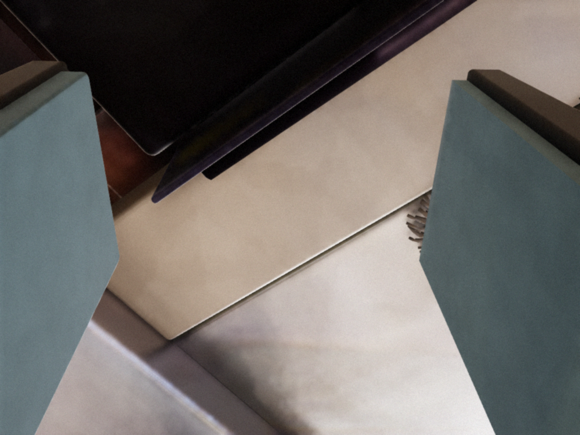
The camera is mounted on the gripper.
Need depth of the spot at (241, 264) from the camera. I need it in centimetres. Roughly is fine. 16 centimetres
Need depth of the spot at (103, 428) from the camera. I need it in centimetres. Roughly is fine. 18 centimetres
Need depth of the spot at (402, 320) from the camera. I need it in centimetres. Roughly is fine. 18 centimetres
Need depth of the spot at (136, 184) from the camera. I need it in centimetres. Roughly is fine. 17 centimetres
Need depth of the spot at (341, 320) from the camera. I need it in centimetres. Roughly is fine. 18 centimetres
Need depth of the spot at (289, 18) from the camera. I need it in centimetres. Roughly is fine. 12 centimetres
